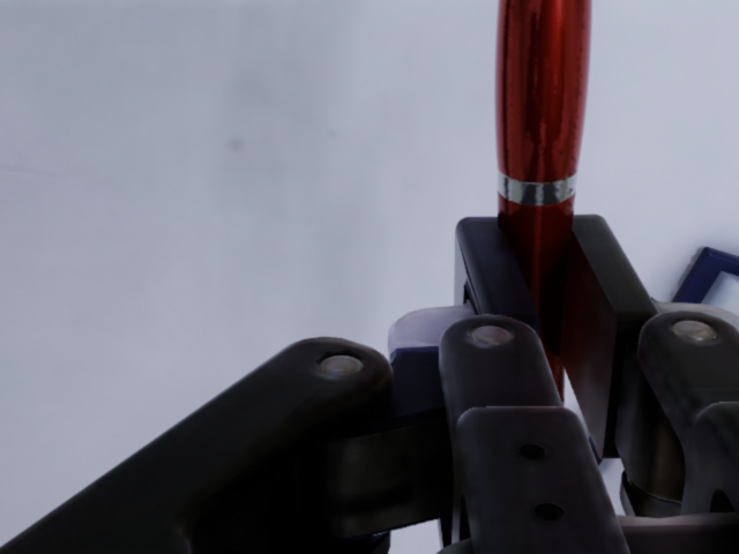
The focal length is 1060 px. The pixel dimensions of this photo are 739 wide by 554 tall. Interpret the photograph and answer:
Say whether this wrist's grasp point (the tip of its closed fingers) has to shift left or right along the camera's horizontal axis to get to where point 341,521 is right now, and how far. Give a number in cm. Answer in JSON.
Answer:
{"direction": "left", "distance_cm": 2.8}

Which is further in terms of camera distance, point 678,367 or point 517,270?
point 517,270

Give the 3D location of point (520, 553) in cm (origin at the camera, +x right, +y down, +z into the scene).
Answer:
(1.2, 2.2, 8.4)

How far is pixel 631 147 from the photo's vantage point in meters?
0.24

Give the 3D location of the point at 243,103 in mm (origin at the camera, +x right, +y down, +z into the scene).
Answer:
(-28, -38, 232)

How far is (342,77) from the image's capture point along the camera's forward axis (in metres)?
0.23

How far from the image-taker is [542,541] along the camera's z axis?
8.6cm

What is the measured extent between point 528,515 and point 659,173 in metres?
0.17

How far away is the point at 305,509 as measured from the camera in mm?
125

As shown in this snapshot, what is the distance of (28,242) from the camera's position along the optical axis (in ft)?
0.81

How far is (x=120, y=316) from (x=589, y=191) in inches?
4.60

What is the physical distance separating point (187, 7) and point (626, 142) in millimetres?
102

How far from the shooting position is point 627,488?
13.6 cm

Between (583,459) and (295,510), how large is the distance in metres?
0.05

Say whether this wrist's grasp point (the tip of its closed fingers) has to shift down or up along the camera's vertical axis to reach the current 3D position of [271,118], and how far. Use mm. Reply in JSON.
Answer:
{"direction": "up", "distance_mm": 34}

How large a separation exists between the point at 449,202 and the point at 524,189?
0.315ft

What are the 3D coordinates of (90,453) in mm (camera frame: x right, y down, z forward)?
(-74, 47, 283)

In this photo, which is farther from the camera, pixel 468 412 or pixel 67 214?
pixel 67 214

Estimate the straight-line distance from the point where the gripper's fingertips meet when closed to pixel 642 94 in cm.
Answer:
8.3

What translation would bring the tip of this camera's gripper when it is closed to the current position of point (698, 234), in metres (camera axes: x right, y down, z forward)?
(0.054, -0.009, 0.084)

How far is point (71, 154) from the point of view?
23.7 centimetres

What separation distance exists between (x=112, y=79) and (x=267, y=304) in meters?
0.07

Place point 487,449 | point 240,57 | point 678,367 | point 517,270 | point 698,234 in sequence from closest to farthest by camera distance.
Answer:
1. point 487,449
2. point 678,367
3. point 517,270
4. point 240,57
5. point 698,234

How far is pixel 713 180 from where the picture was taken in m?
0.25

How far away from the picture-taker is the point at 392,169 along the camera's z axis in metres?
0.24

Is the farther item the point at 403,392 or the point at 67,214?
the point at 67,214

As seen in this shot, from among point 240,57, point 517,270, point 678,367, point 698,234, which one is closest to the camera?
point 678,367
